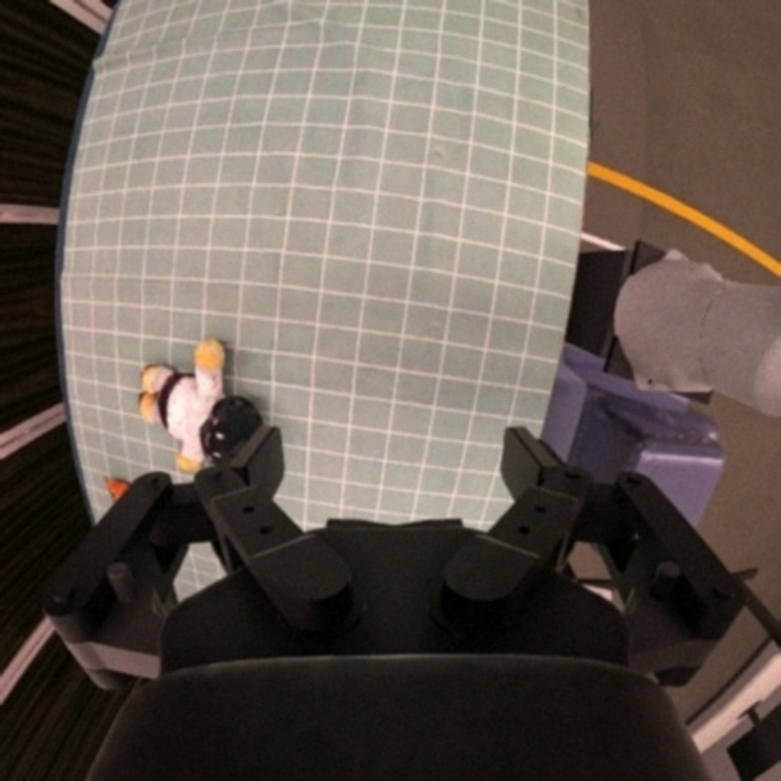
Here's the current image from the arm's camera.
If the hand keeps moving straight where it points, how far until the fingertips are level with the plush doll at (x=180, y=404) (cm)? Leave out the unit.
23.9
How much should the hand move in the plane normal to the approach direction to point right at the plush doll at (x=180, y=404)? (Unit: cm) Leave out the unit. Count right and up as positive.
-24.1, -6.4
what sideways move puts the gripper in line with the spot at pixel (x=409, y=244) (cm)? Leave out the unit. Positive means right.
+2.0
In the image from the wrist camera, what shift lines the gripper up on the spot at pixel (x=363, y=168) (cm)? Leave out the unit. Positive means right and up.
-3.0, +19.0
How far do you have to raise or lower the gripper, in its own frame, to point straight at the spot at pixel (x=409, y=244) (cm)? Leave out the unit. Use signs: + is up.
+10.3
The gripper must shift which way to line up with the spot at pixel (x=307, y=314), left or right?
left
